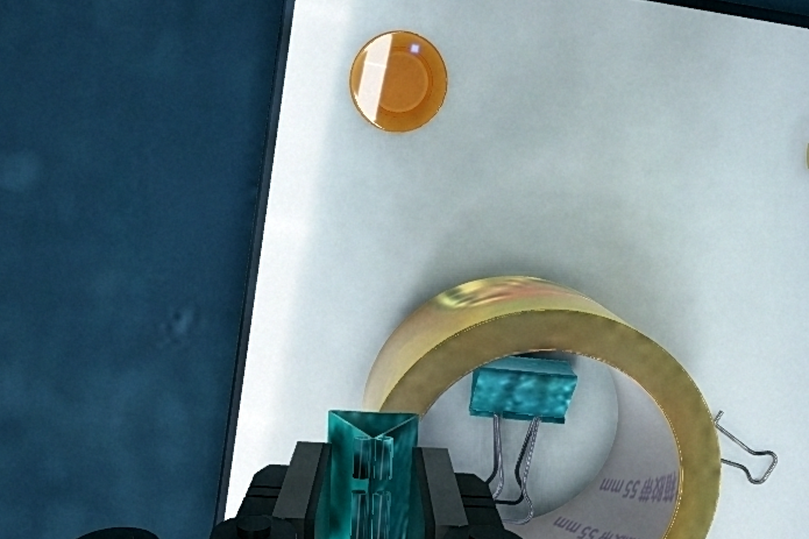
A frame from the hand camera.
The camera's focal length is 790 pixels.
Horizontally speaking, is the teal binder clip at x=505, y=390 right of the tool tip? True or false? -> True.
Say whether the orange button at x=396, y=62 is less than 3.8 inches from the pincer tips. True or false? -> False.
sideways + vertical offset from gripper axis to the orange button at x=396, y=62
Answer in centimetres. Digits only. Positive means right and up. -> 0.6, 9.4
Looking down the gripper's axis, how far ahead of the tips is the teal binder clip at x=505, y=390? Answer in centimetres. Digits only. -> 10.8
